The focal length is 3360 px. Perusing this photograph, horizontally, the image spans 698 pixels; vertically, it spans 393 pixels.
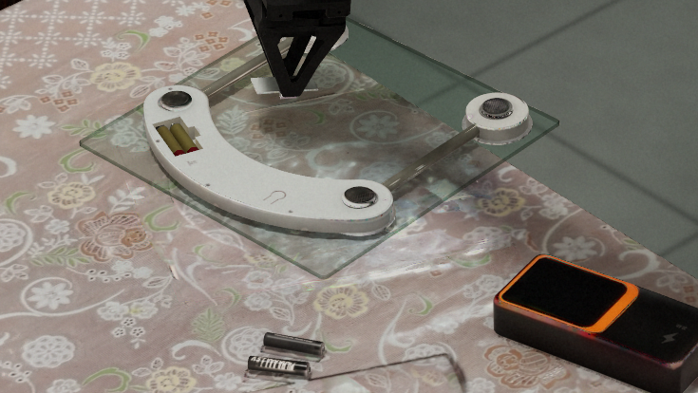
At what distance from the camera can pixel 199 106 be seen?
2.610 meters

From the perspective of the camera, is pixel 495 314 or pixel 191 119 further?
pixel 191 119

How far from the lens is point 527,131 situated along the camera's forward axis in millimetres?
2590

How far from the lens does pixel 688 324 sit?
2347 mm

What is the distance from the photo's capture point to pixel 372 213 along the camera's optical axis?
2.489 meters

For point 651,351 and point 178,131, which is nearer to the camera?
point 651,351

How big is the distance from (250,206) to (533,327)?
25.8 cm

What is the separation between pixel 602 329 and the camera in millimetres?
2344

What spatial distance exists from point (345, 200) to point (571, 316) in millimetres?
226

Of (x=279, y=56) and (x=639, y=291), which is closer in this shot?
(x=639, y=291)

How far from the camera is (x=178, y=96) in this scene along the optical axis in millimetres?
2617

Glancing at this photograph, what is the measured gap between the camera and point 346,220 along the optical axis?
248.5 cm

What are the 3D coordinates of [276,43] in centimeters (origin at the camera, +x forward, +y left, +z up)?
(253.3, 5.4, 11.6)

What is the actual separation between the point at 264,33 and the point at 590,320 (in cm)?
35.5

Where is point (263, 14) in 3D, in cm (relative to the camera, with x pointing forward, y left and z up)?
(251.7, 6.4, 13.6)

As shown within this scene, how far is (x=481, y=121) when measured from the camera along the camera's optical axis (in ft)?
8.465

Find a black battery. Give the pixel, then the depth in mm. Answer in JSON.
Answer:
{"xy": [256, 365], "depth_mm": 2365}

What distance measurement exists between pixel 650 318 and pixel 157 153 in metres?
0.436
